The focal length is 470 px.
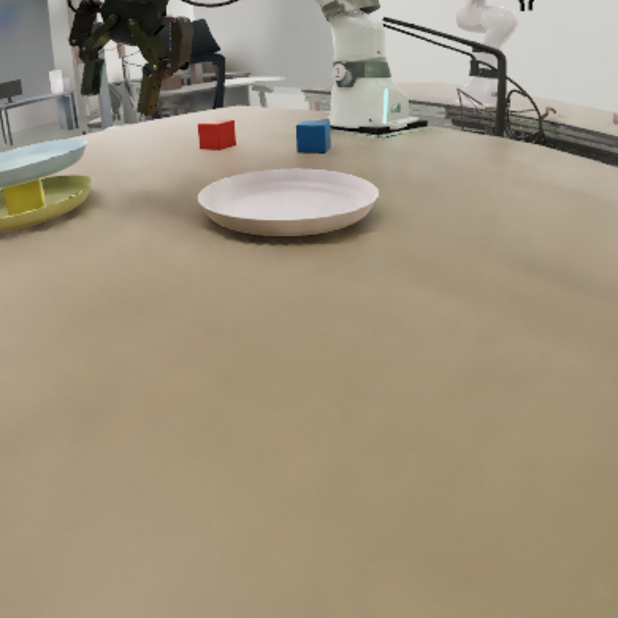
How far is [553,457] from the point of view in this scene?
19.3 cm

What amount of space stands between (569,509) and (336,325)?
6.88 inches

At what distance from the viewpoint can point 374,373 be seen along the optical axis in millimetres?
252

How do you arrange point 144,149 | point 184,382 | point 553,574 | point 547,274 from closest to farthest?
point 553,574, point 184,382, point 547,274, point 144,149

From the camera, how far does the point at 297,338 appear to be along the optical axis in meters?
0.282

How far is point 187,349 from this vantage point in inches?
10.70

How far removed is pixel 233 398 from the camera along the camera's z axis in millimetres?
235

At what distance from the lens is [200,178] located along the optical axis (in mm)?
625

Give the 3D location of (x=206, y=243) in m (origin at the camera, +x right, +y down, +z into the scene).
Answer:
(-0.092, -0.059, 0.413)

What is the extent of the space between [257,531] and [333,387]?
9.4cm

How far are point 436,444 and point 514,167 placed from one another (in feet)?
2.033

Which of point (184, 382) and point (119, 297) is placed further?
point (119, 297)

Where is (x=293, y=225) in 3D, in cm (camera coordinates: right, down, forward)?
(-1.3, -7.1, 39.8)

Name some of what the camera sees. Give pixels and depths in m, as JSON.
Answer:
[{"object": "yellow plate", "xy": [75, 190], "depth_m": 0.580}, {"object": "blue plate", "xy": [2, 173], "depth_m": 0.417}]

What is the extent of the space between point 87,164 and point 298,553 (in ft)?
2.683

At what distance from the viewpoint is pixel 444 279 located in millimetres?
348

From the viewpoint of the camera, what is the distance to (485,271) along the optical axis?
0.360 meters

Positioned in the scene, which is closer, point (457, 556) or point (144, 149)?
point (457, 556)
